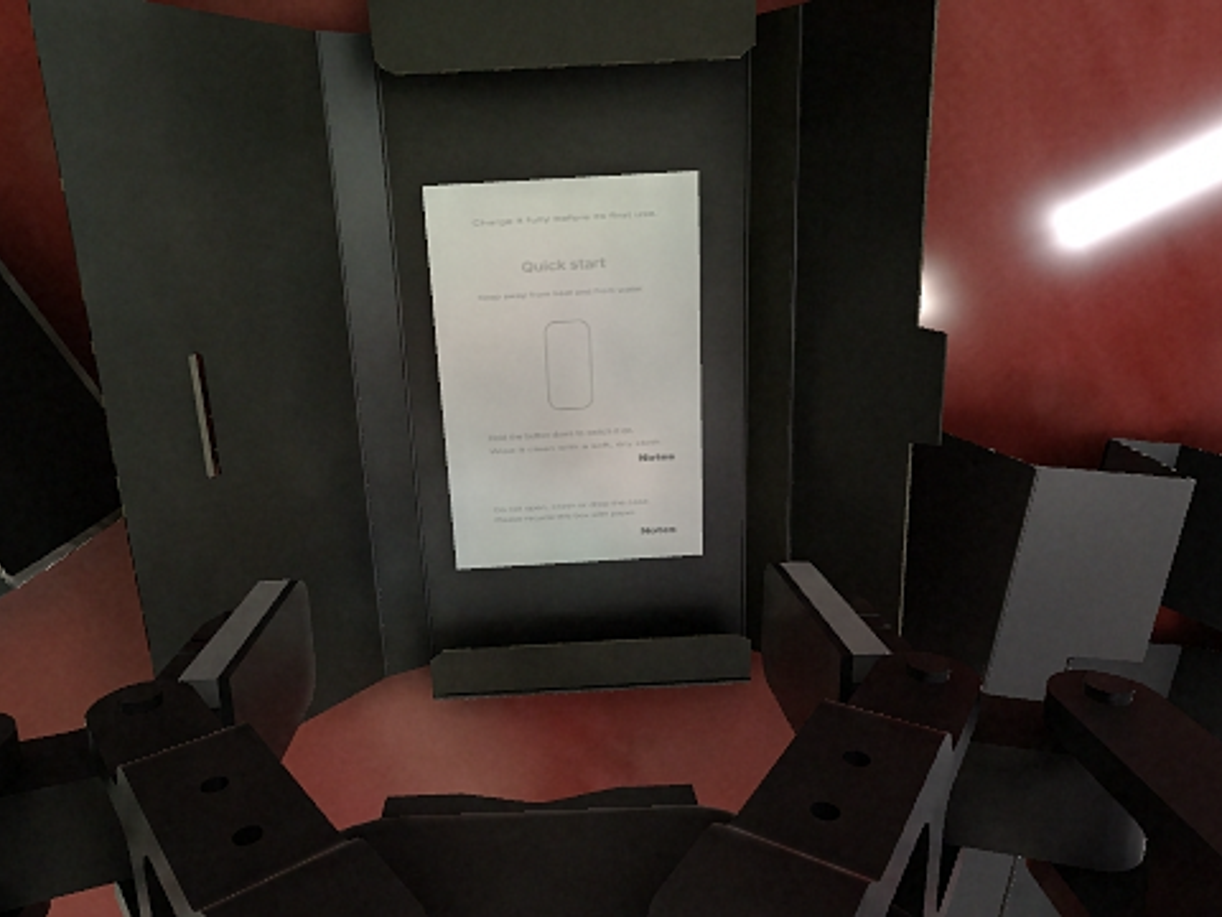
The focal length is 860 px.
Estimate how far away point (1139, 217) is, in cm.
22.8
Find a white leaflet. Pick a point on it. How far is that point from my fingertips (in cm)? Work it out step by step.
Where the fingertips would meet: at (538, 615), depth ≈ 15.2 cm
White leaflet: at (561, 424), depth ≈ 23.5 cm
Forward = object depth − fingertip depth = 23.5 − 15.2 = 8.3 cm
Right of the fingertips ≈ 0.4 cm
Down from the fingertips ≈ -3.7 cm
Straight-line distance = √(forward² + right² + down²) = √(8.3² + 0.4² + (-3.7)²) = 9.1 cm
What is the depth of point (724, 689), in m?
0.261
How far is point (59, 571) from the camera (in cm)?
24.6
